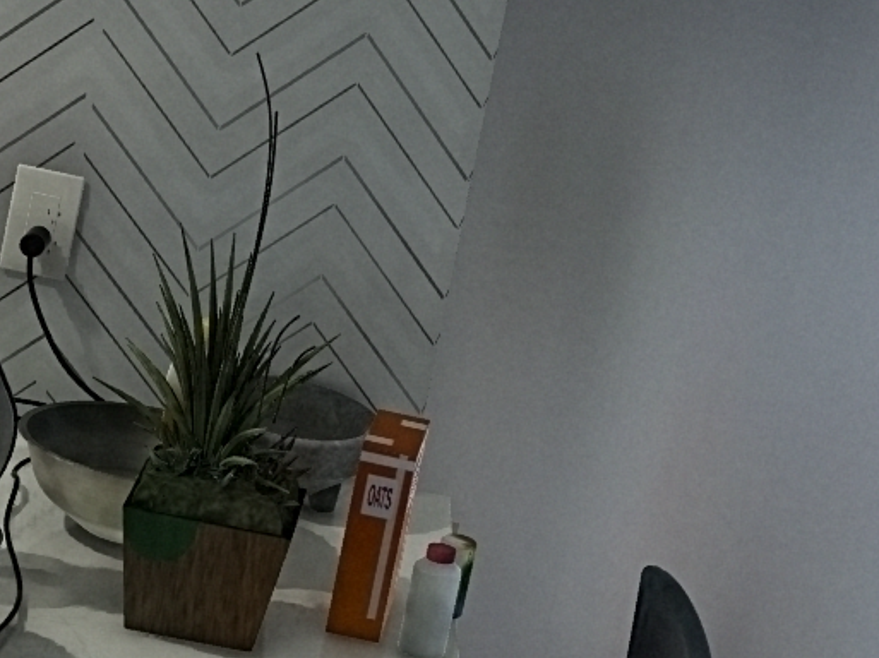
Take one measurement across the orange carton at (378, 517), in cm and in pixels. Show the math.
Physical size ≈ 24.7 cm
Edge pixels: (354, 637), (400, 413)
Size in pixels = √((400 - 354)² + (637 - 413)²) = 229 px
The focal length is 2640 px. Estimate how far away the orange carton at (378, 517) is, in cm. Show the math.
Depth = focal length · physical size / size in pixels = 2640 · 24.7 / 229 = 284.8 cm
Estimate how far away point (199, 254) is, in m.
3.155
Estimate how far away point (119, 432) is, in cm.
298.9
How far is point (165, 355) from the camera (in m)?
3.191
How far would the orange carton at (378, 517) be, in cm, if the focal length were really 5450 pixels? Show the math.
Depth = focal length · physical size / size in pixels = 5450 · 24.7 / 229 = 587.8 cm
